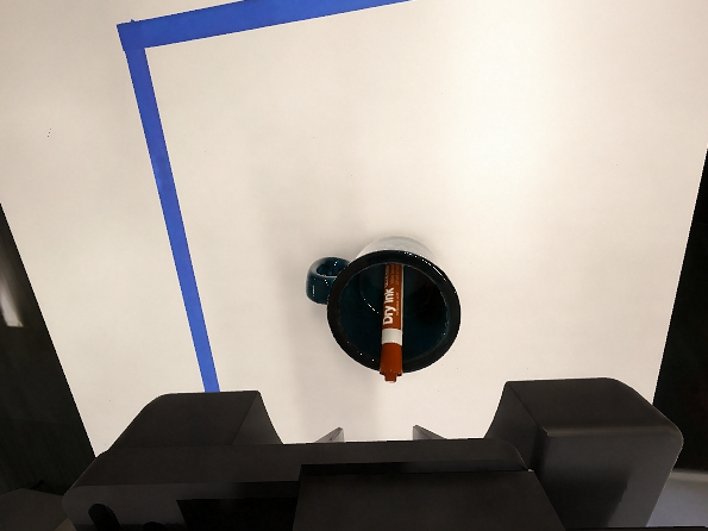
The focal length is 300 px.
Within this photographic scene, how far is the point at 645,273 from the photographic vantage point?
27.5 cm

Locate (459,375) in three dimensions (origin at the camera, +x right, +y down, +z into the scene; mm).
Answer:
(119, 124, 336)

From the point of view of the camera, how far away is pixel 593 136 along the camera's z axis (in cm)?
25.4

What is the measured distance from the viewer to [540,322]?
0.304m

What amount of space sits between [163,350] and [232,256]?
0.181 m

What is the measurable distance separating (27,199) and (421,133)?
486 mm

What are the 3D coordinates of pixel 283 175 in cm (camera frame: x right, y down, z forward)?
(-7.3, -9.4, 31.1)

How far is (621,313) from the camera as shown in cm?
28.8

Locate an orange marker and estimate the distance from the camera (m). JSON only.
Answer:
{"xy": [392, 325], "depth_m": 0.243}

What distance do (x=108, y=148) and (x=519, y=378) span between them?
0.523 meters

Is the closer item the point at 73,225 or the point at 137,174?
the point at 137,174

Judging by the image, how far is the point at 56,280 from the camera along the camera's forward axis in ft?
1.330

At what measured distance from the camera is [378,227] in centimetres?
30.8

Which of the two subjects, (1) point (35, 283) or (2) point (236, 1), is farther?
(1) point (35, 283)

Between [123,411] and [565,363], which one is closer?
[565,363]

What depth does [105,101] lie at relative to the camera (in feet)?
1.064

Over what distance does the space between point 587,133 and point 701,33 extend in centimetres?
9.4

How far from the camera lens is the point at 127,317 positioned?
400mm
